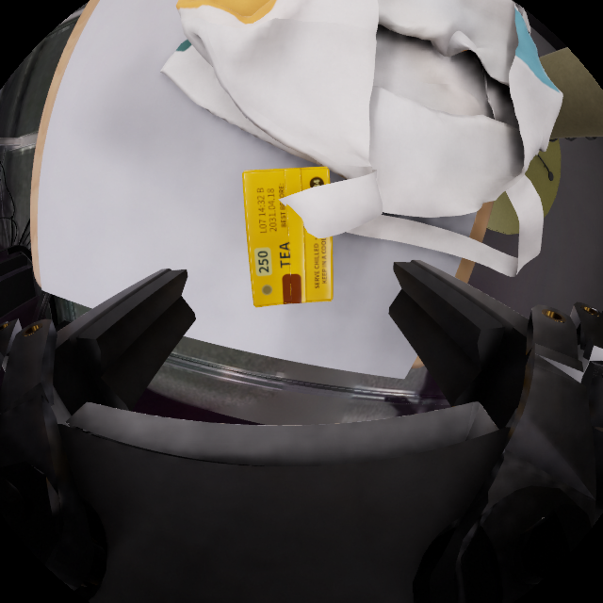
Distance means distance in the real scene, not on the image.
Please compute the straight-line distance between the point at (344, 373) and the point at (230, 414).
About 61.2 cm.
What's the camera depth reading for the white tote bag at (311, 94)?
It's 11.7 cm away.
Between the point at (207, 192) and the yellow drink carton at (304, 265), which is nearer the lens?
The yellow drink carton at (304, 265) is closer to the camera.
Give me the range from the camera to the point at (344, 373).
I'd say 107.2 cm.
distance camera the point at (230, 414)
I'd say 116.6 cm.
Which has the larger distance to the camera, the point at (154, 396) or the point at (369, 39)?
That would be the point at (154, 396).
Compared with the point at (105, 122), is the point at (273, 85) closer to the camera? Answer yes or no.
yes
